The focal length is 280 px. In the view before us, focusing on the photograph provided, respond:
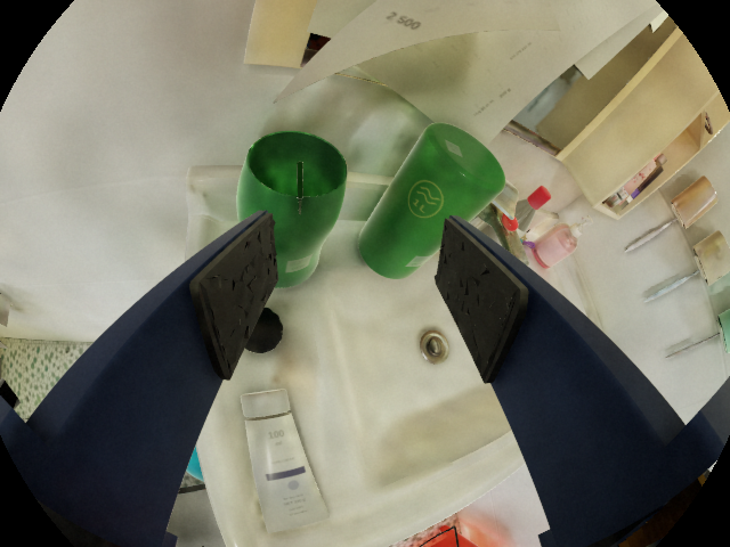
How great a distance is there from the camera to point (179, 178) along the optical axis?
0.936 feet

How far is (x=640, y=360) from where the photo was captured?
0.39 m

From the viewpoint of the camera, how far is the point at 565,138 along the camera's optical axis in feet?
1.10

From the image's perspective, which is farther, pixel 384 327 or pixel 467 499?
pixel 384 327

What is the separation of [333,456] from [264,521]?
0.12m

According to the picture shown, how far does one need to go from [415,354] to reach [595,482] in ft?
1.63

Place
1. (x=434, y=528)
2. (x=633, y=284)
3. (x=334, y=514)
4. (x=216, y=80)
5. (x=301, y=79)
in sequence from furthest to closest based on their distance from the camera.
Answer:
(x=434, y=528)
(x=633, y=284)
(x=334, y=514)
(x=216, y=80)
(x=301, y=79)

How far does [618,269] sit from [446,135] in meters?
0.58

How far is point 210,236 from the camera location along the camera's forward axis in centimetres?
30.6

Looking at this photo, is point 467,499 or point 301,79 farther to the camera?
point 467,499

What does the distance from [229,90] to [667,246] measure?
2.681 ft

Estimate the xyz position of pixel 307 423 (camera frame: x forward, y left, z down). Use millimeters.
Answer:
(274, 65, 169)

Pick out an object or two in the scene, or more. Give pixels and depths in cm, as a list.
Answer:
- pink pump bottle (562,246): 49.7 cm
- green container (467,164): 22.8 cm
- white tube (282,483): 21.4 cm

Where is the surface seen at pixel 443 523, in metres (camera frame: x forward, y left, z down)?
(0.898, -0.377, 1.207)

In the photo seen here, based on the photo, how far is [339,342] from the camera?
0.37 m

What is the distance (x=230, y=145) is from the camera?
271 mm

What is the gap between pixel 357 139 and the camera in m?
0.31

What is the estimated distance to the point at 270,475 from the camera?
0.21 m
